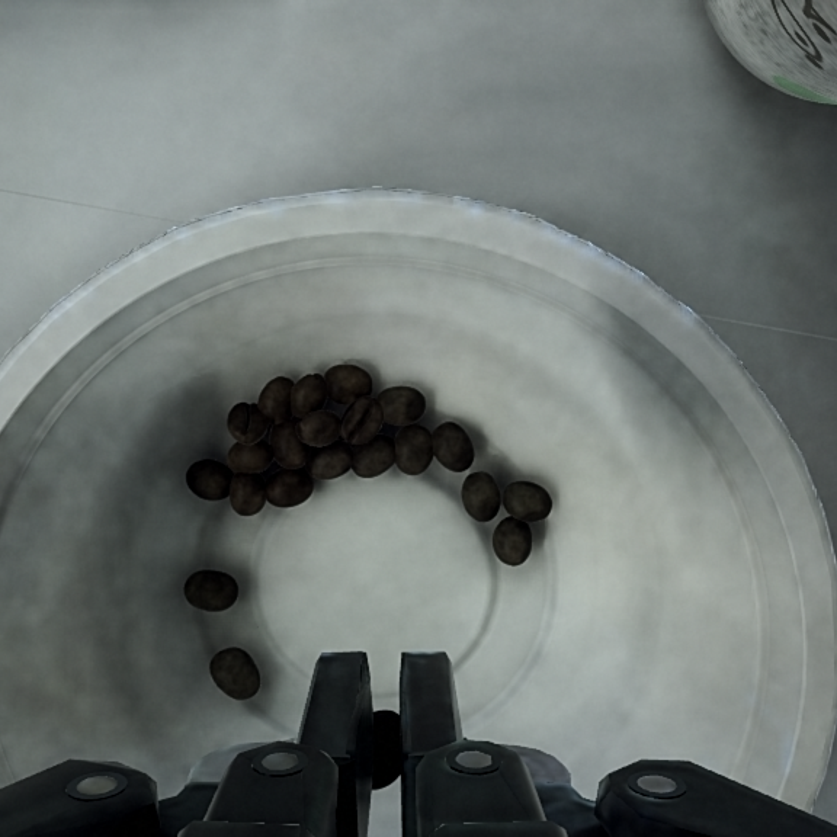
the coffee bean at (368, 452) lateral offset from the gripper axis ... Left 0.3 cm
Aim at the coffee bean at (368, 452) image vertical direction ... Up
